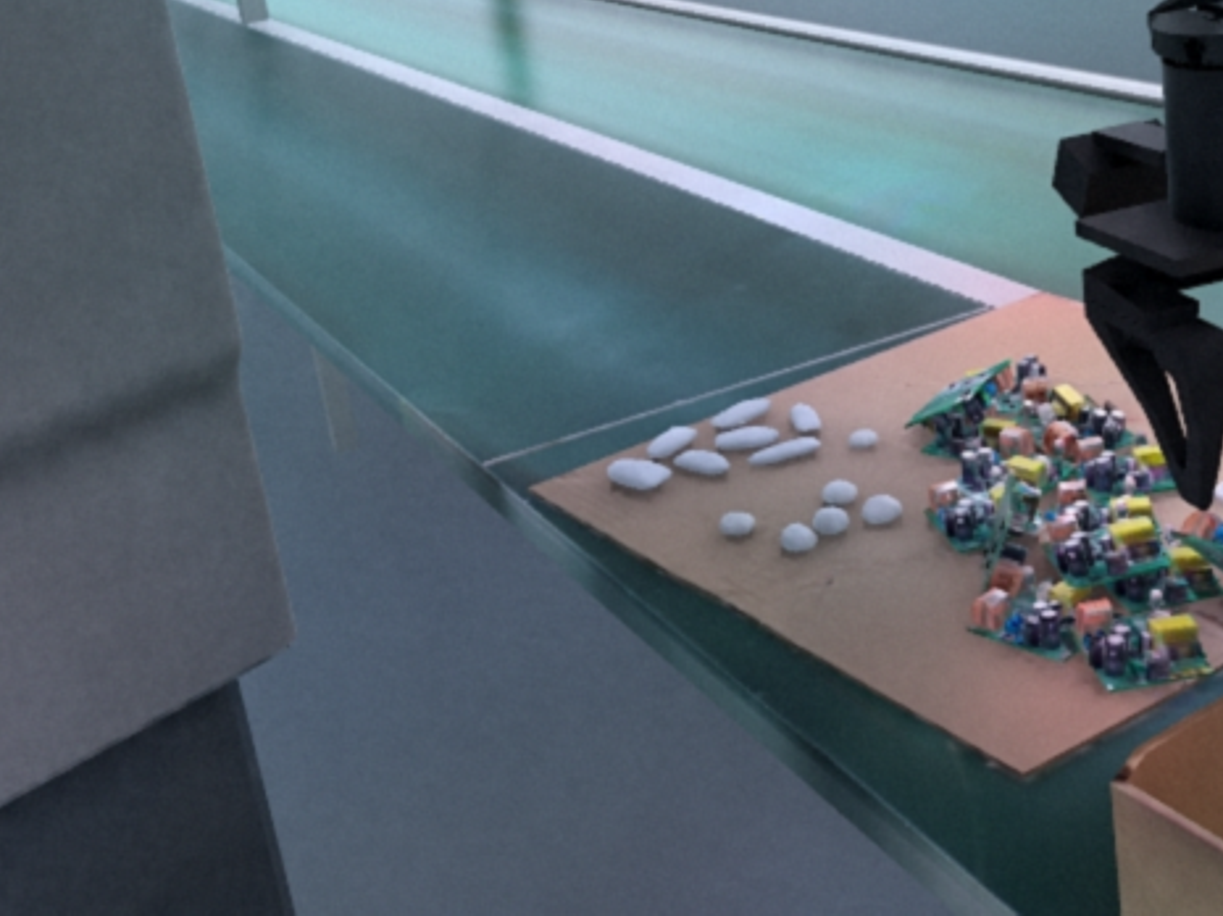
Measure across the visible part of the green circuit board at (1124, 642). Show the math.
Physical span ≈ 4.6 cm
Edge pixels: (1081, 650), (1198, 630)
Span in pixels = √((1198 − 1081)² + (650 − 630)²) = 119 px
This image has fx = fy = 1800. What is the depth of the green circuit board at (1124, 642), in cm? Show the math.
Distance from the camera = focal length × physical span ÷ span in pixels = 1800 × 4.6 ÷ 119 = 69.6 cm
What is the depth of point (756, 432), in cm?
97.1
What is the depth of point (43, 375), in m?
0.599
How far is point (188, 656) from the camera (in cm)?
66.7
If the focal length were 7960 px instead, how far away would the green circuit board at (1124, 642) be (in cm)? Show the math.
Distance from the camera = focal length × physical span ÷ span in pixels = 7960 × 4.6 ÷ 119 = 307.7 cm
